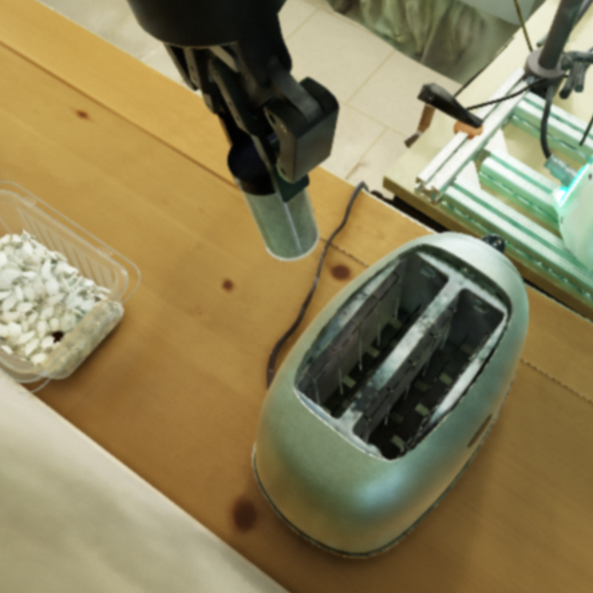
### What's the actual width of the toaster @ (352,387)? Answer in metres. Return JSON.
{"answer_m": 0.166}

### Along whichever side is longest, how long is the toaster @ (352,387)? Answer in metres. Return JSON.
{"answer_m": 0.290}

### Work out whether the power cord @ (273,352) or the toaster @ (352,387) is the more distant one. Return JSON.
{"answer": "power cord"}

